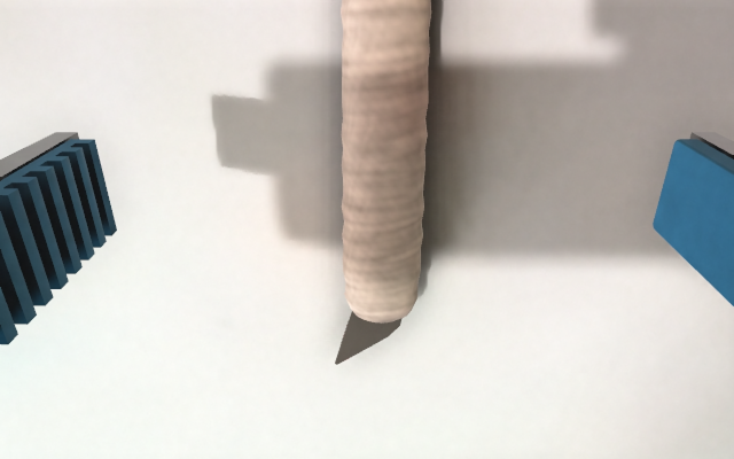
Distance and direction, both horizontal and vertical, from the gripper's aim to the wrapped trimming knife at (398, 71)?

0.3 centimeters to the right / 1.4 centimeters up

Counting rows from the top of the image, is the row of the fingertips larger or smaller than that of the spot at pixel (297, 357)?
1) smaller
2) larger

1

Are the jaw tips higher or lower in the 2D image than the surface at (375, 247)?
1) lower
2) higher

2

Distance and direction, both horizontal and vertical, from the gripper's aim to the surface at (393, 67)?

0.2 centimeters to the right / 1.4 centimeters up

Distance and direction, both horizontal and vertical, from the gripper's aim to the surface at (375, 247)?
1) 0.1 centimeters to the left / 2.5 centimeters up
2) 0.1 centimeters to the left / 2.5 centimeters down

2

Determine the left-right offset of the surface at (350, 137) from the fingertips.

0.6 centimeters to the left

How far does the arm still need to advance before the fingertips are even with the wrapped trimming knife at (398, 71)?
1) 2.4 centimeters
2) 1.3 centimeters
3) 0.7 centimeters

1

